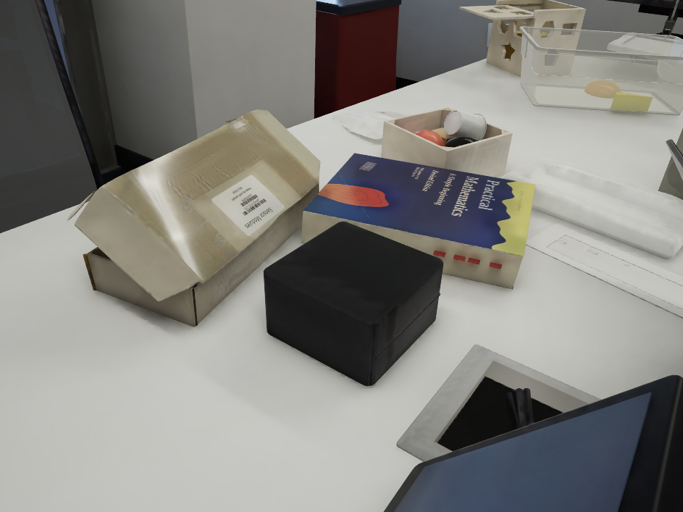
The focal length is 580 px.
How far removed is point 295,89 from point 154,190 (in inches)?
83.26

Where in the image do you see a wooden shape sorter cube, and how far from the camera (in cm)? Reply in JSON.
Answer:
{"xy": [568, 19], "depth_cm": 126.1}

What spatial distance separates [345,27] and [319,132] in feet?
6.700

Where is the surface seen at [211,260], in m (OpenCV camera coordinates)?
(-0.118, 0.004, 0.524)

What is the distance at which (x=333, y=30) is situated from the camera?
2.788 metres

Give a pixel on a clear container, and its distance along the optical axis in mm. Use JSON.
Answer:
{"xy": [592, 64], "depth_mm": 1054}

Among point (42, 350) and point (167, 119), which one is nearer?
point (42, 350)

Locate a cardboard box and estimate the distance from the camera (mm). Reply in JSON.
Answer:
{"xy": [152, 245], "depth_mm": 497}

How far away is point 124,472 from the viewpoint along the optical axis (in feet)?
1.302

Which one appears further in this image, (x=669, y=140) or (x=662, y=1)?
(x=662, y=1)

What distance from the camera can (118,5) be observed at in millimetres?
2138

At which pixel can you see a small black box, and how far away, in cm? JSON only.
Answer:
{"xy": [345, 308], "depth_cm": 44.9}

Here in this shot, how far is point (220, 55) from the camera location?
212.9cm

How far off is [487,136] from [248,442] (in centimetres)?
60.2

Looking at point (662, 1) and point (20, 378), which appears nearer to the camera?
point (20, 378)

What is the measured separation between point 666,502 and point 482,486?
0.093m

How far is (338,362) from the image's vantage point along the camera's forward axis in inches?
18.79

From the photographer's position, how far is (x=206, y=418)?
0.439 meters

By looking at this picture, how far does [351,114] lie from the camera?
1.016 m

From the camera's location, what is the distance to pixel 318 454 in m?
0.415

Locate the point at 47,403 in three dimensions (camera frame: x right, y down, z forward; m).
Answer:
(-0.227, 0.113, 0.447)
